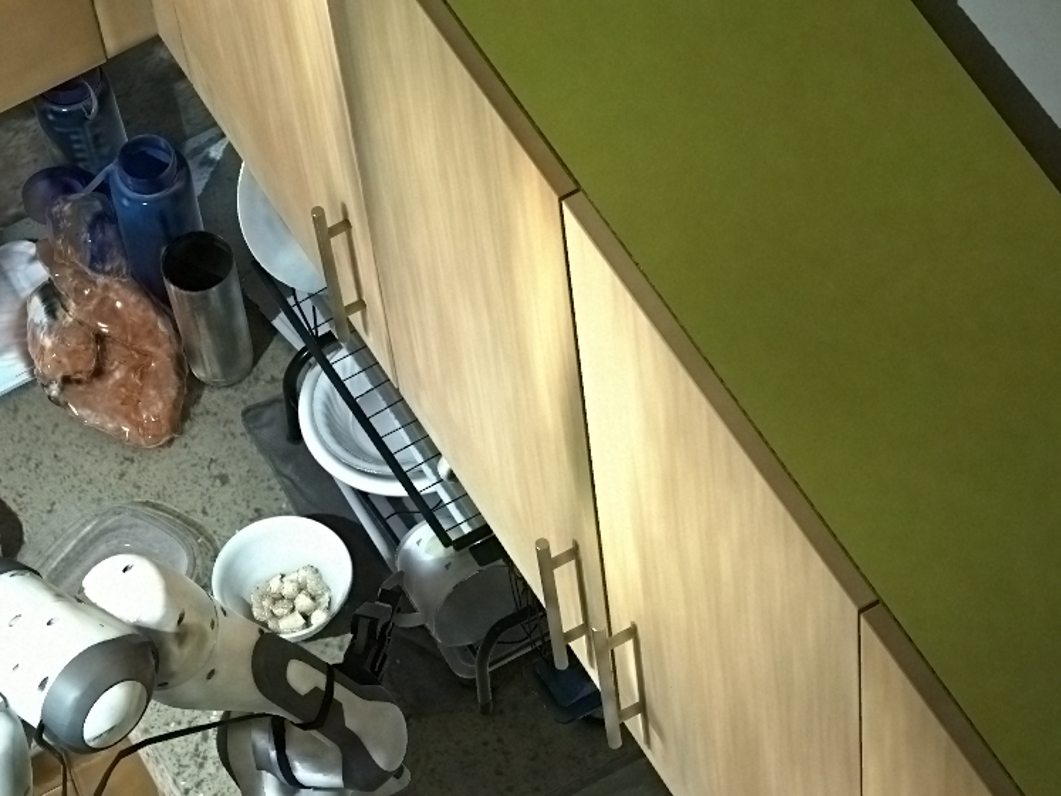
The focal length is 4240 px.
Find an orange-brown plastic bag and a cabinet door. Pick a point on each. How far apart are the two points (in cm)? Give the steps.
Orange-brown plastic bag: pixel (95, 380), depth: about 459.1 cm
Cabinet door: pixel (452, 128), depth: about 322.8 cm
Gap across the image: about 37.4 cm
Depth gap = 459.1 - 322.8 = 136.3 cm
Distance = sqrt(gap across the image^2 + depth gap^2) = sqrt(37.4^2 + 136.3^2) = 141.3 cm
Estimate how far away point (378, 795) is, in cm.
418.8
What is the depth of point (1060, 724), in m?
2.774
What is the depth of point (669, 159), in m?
3.043
